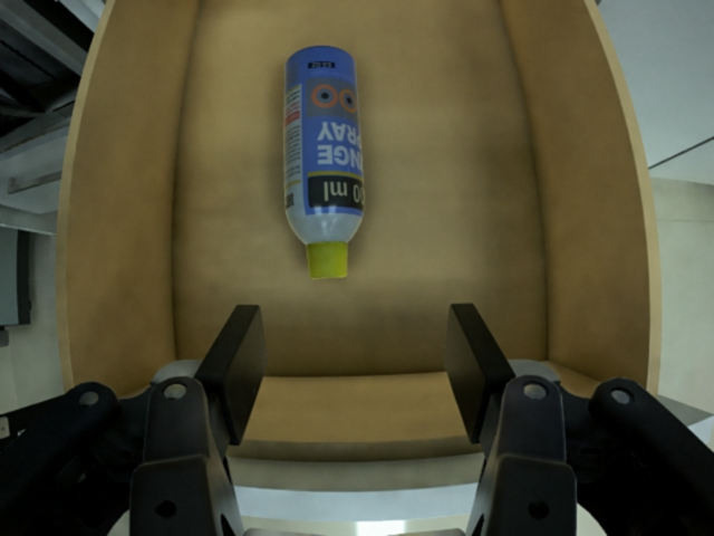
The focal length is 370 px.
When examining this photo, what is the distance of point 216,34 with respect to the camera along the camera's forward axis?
348 mm

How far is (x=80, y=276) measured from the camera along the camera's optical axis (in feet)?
0.67

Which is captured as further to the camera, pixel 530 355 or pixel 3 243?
pixel 3 243

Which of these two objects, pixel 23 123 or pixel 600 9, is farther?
pixel 23 123

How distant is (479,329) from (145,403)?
0.08 m

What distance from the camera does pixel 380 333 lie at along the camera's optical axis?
0.32m

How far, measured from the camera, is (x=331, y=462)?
0.17 metres

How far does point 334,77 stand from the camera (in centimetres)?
27.3

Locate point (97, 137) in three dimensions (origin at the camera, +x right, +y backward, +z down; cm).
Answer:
(-19.5, -21.5, -9.8)

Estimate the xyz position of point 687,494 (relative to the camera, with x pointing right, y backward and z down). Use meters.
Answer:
(0.054, -0.034, 0.037)

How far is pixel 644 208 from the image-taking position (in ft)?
0.57

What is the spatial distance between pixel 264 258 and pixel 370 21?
28.1cm

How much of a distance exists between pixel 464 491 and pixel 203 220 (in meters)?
0.32

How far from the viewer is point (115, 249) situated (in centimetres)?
24.5

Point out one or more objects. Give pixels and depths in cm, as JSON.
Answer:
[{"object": "spray bottle", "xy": [310, 197], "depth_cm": 26.6}]

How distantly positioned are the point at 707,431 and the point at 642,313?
0.308 ft

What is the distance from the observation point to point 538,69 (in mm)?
284

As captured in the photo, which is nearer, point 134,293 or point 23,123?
point 134,293
